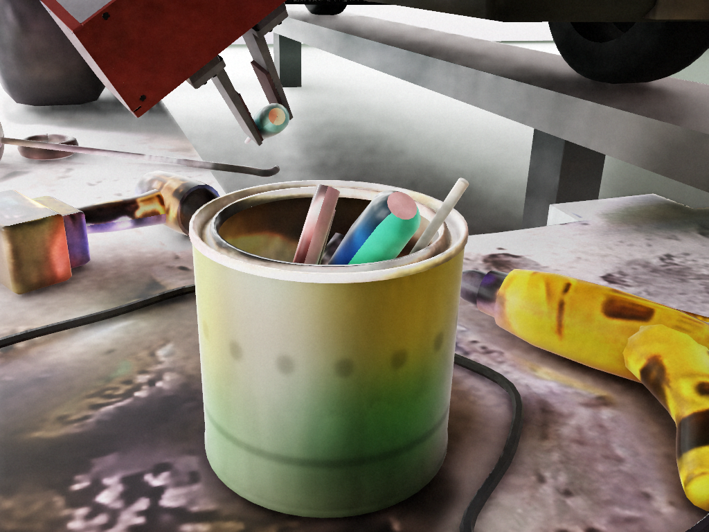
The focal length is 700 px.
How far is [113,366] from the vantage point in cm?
54.4

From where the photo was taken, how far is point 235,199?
17.89 inches

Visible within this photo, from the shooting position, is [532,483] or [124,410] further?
[124,410]

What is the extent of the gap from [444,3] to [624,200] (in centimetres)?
36.3

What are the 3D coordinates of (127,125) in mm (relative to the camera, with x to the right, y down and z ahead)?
(-428, -265, 1317)

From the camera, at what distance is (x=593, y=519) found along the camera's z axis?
0.406 m

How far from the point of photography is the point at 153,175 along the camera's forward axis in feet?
2.661

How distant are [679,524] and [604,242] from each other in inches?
18.13

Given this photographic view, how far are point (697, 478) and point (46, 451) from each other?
0.398m

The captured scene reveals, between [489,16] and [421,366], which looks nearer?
[421,366]

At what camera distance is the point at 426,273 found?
1.185 ft

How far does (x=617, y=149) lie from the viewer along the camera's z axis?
1622 mm

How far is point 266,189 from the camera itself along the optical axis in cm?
47.2

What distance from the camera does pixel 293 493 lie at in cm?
39.6

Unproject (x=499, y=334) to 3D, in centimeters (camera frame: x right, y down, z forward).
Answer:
(12.6, 5.9, 60.8)

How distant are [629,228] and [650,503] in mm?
508

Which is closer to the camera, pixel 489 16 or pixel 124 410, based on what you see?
pixel 124 410
